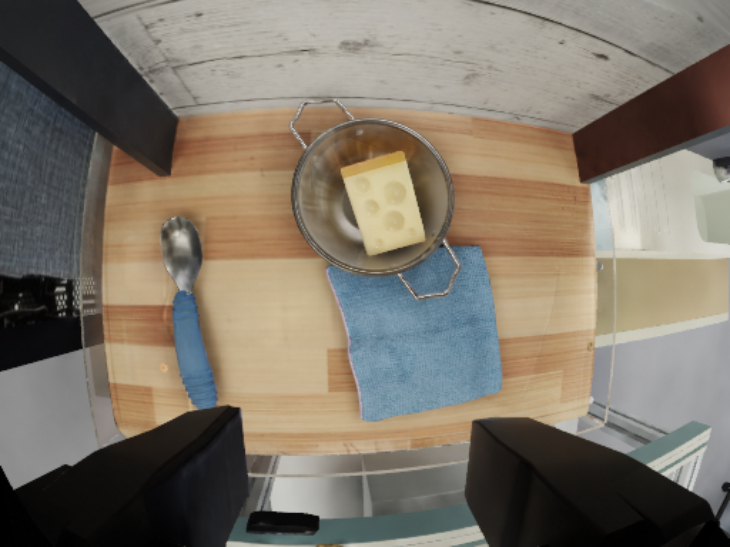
Q: Estimate the distance that separates the silver metal bowl at pixel x=338, y=144 and the spoon at pixel x=188, y=262. [centimetres] A rough figure will do.
A: 13
Q: How far does the silver metal bowl at pixel x=338, y=144 lie from the point of view of this shot (centimetres)? A rough figure will do.
A: 21
Q: Tell me how far into the scene the cheese wedge at pixel x=384, y=184 sits, measured from the camera. [centimetres] A rough figure will do.
A: 19
Q: Camera-to-spot at x=361, y=386 range (centimetres)? A rough figure will do.
A: 22
